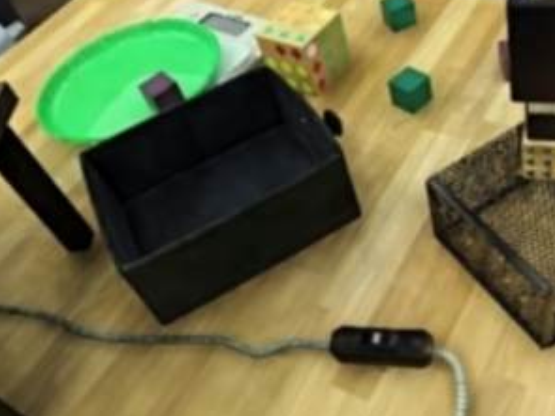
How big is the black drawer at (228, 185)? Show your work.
Physical span: about 18.9 cm
Endpoints: (107, 246), (342, 129)
Apparent span = sqrt((342 - 107)^2 + (246 - 129)^2) = 263 px
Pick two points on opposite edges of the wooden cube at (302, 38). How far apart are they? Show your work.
Physical span: about 7.6 cm
Endpoints: (278, 14), (339, 75)
Apparent span = sqrt((339 - 278)^2 + (75 - 14)^2) = 86 px
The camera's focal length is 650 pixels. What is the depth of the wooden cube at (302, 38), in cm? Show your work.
Distance from the camera = focal length * physical span / apparent span = 650 * 7.6 / 86 = 57.4 cm
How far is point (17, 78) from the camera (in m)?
0.71
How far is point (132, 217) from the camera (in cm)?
51.5
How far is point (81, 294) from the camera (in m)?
0.48
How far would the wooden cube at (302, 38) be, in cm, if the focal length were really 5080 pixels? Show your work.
Distance from the camera = focal length * physical span / apparent span = 5080 * 7.6 / 86 = 448.9 cm
